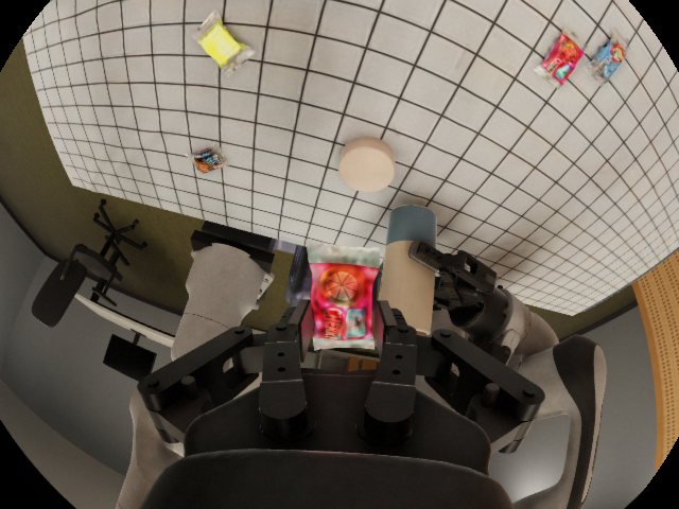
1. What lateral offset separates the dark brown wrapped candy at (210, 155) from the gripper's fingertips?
left: 18 centimeters
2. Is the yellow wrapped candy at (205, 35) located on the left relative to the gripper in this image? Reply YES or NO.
YES
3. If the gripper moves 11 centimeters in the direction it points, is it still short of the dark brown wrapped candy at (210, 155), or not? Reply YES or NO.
YES
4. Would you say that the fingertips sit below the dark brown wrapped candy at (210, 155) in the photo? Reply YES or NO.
YES
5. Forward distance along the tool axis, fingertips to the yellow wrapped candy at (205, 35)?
6 centimeters
